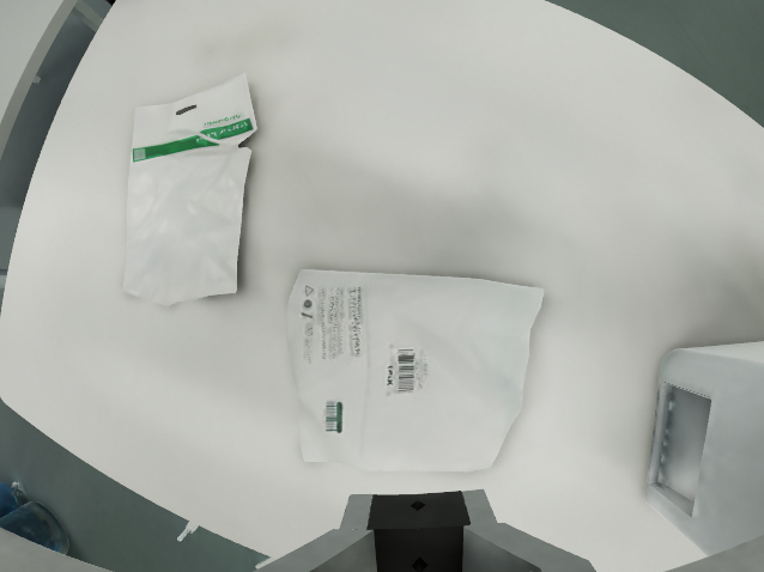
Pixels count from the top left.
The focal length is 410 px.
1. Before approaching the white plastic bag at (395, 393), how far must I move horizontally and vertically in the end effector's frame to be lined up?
left by 12 millimeters / down by 24 millimeters
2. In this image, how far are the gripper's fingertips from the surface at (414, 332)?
224 millimeters
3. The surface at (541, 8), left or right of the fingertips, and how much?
right by 128 millimeters
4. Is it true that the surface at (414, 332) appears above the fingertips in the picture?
yes
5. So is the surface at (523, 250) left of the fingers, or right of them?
right
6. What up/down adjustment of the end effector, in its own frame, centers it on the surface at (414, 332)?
up by 23 millimeters
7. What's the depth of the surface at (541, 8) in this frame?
302 millimeters
